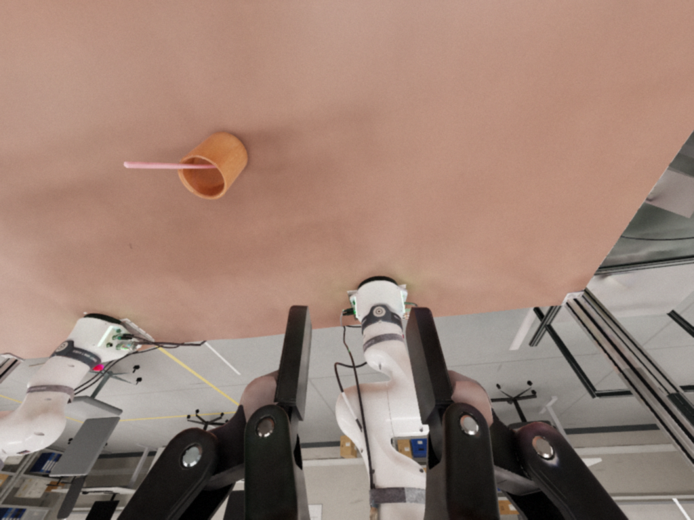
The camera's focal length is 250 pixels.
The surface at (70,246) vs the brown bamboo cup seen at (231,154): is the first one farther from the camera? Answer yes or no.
yes
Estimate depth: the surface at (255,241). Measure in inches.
27.7 inches
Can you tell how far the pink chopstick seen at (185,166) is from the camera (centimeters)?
42.4 centimeters
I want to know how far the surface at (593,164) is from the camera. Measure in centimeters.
55.9 centimeters
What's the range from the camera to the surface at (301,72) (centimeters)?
44.5 centimeters
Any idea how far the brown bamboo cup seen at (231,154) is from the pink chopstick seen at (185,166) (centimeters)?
8.6 centimeters
